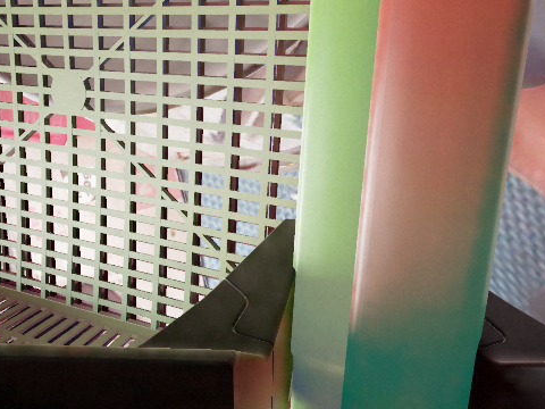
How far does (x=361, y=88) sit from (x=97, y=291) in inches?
7.01

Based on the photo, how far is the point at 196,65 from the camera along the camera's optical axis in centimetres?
17.8

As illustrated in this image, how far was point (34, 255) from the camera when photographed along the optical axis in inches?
33.90

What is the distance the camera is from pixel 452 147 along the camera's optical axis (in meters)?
0.051

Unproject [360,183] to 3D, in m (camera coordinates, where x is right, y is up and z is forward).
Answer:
(0.013, 0.003, 0.073)

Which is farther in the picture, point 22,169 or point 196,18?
point 22,169

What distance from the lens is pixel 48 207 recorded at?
0.734 feet

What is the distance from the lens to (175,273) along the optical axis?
28.86 inches

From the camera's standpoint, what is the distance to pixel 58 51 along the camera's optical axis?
205 mm

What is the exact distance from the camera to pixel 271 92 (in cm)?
16.6

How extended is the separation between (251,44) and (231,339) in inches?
9.00

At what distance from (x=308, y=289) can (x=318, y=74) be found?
34mm

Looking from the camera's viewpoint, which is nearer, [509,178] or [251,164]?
[251,164]

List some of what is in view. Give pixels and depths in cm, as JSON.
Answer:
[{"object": "green plastic basket", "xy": [344, 50], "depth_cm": 7.1}]

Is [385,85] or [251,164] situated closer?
[385,85]

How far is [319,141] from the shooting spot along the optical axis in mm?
75

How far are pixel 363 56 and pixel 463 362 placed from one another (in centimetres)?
4.3

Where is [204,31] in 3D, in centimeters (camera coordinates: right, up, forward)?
(-2.4, 6.1, 17.4)
